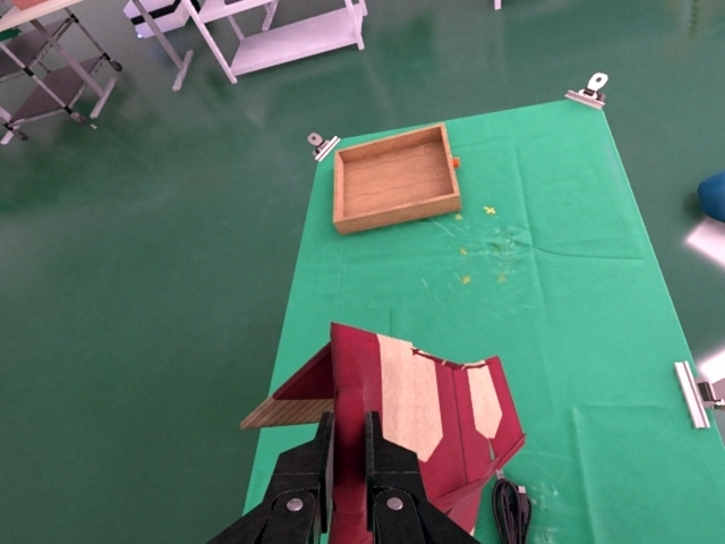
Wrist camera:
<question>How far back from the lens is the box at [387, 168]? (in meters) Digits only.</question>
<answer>0.826</answer>
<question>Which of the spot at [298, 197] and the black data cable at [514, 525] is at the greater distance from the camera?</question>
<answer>spot at [298, 197]</answer>
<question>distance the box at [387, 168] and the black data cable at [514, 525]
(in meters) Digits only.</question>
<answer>0.643</answer>
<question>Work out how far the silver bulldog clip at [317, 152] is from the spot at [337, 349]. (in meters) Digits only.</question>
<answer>0.840</answer>
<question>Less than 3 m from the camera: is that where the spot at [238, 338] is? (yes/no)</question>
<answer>yes</answer>
